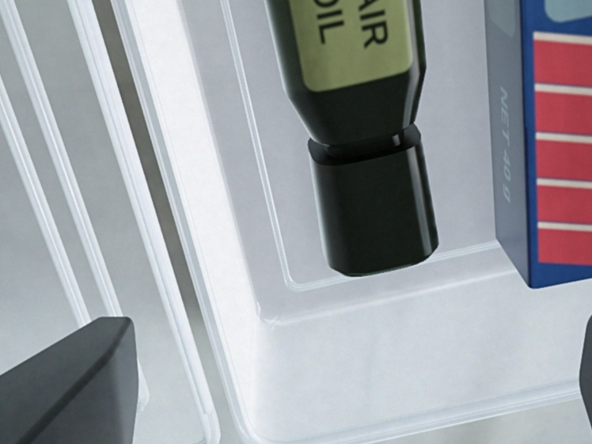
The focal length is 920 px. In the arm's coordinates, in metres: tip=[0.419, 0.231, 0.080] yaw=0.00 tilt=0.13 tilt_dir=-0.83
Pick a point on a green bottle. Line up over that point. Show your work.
Green bottle: pixel (320, 23)
Where the gripper would land: (287, 122)
Offset right in the picture ≈ 0.004 m
Offset up in the picture ≈ 0.025 m
Picture right, in the arm's axes = (cos(yaw), sin(yaw)) = (cos(0.00), sin(0.00)) = (1.000, 0.000)
Picture up, in the arm's axes = (-sin(yaw), cos(yaw)) = (0.000, 1.000)
Move = offset right * picture right + offset up * picture up = 0.004 * (1.000, 0.000) + 0.025 * (0.000, 1.000) = (0.004, 0.025) m
Target = tip + move = (0.419, 0.231) + (0.004, 0.025) = (0.423, 0.256) m
Distance to move = sqrt(0.004^2 + 0.025^2) = 0.025 m
Already lined up (within 0.02 m)? 0.025 >= 0.02, so no
